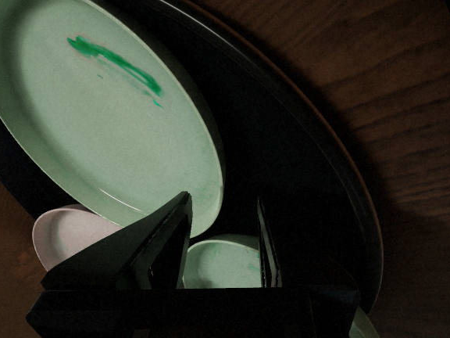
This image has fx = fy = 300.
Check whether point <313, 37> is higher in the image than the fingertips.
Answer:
Yes.
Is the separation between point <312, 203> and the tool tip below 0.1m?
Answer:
Yes
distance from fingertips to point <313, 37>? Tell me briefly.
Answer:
The straight-line distance between the gripper tips and point <313, 37> is 89mm.
